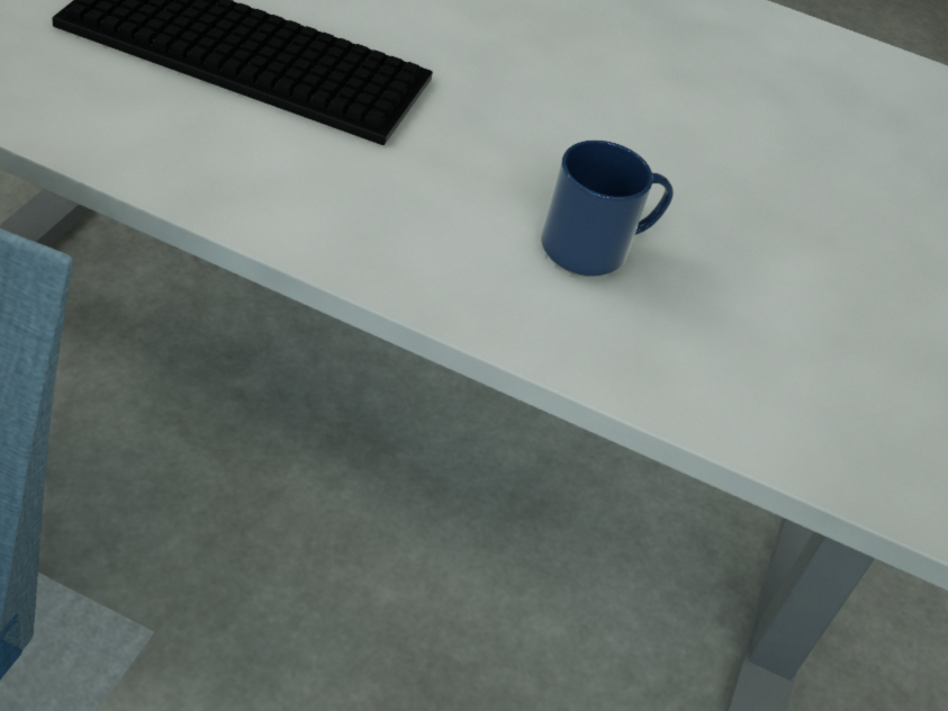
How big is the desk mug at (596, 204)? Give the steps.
True size ≈ 12.0 cm
Endpoints: (551, 260), (637, 154)
Size in the image = √((637 − 551)² + (260 − 154)²) = 136 px
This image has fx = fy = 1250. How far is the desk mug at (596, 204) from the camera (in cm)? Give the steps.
Depth = focal length × true size ÷ size in the image = 1250 × 12.0 ÷ 136 = 110.3 cm
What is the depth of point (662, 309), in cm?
109.1
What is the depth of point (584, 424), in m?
1.008
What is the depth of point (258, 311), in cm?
200.5
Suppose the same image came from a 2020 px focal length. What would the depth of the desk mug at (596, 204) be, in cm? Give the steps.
Depth = focal length × true size ÷ size in the image = 2020 × 12.0 ÷ 136 = 178.2 cm
